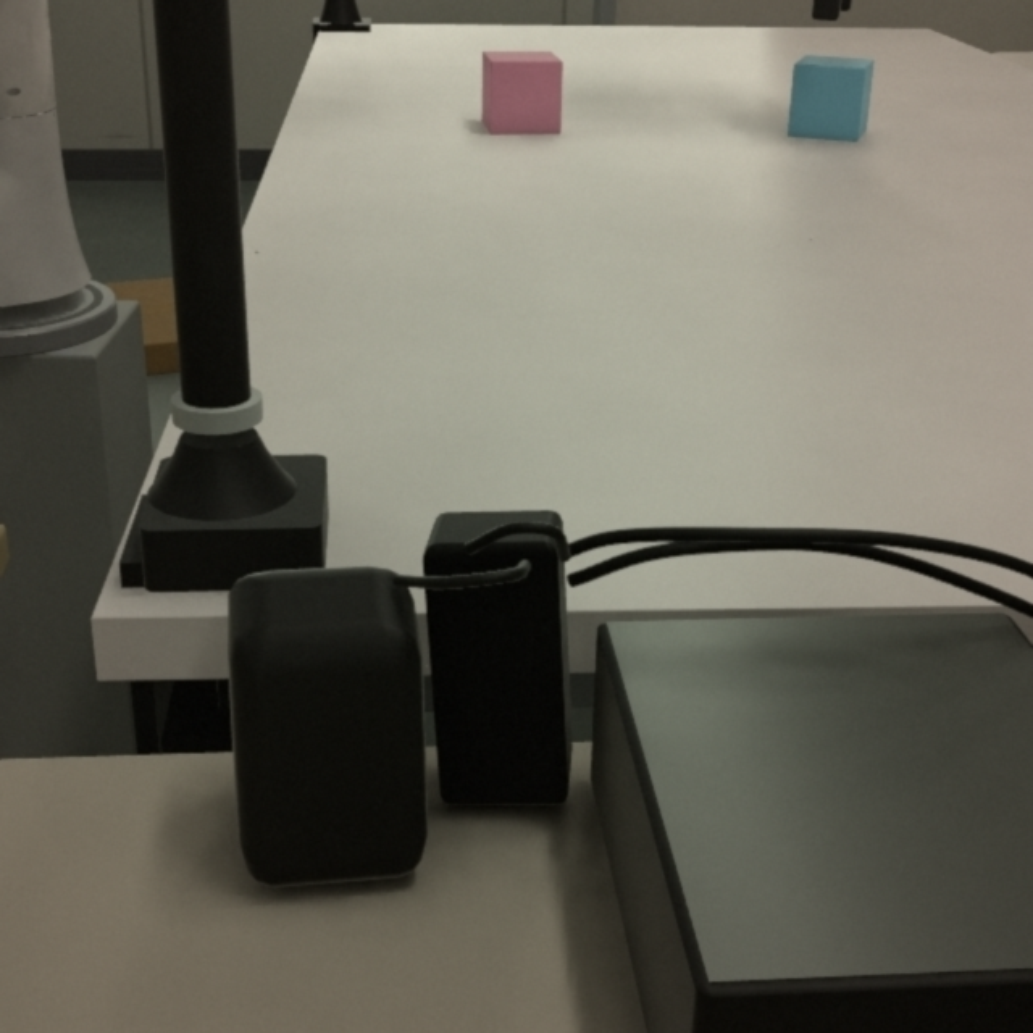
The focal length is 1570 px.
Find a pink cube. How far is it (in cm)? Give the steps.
Position in the image: (510, 79)
Endpoints: (522, 51), (522, 133)
Size in the image = 133 - 51 = 82 px
True size ≈ 7.2 cm
Depth = focal length · true size / size in the image = 1570 · 7.2 / 82 = 137.9 cm
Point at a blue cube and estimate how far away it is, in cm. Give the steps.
Position in the image: (841, 92)
Endpoints: (826, 140), (834, 56)
Size in the image = √((834 - 826)² + (140 - 56)²) = 84 px
True size ≈ 7.4 cm
Depth = focal length · true size / size in the image = 1570 · 7.4 / 84 = 138.3 cm
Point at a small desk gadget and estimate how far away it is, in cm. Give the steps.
Position in the image: (346, 683)
Endpoints: (320, 568), (336, 882)
Size in the image = √((336 - 320)² + (882 - 568)²) = 314 px
True size ≈ 9.1 cm
Depth = focal length · true size / size in the image = 1570 · 9.1 / 314 = 45.5 cm
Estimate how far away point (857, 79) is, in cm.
130.5
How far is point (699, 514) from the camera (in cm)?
61.8
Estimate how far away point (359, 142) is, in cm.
128.7
